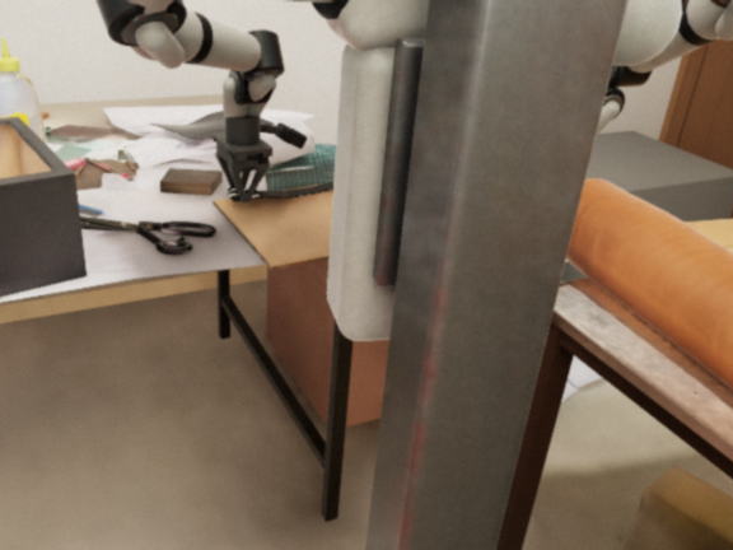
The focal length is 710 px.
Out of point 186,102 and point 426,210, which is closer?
point 426,210

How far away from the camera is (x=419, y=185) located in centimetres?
55.7

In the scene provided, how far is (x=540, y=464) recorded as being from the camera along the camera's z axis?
108.6cm

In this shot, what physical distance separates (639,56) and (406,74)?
196 mm

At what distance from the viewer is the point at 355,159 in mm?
619

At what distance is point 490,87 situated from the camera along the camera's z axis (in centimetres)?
46.0

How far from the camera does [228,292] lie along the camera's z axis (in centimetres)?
205.1

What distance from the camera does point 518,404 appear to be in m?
0.605

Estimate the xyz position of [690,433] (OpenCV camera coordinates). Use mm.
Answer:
(362, 177, 808)

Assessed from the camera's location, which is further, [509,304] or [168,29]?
[168,29]

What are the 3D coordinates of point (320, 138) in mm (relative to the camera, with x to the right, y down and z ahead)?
(-154, -451, 2325)

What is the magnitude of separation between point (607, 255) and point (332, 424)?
2.216ft

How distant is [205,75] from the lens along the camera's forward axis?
205.4 cm

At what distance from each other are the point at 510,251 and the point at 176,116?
1.208 meters

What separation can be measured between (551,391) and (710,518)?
0.635 metres

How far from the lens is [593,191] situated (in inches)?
41.17

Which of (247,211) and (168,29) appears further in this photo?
(247,211)
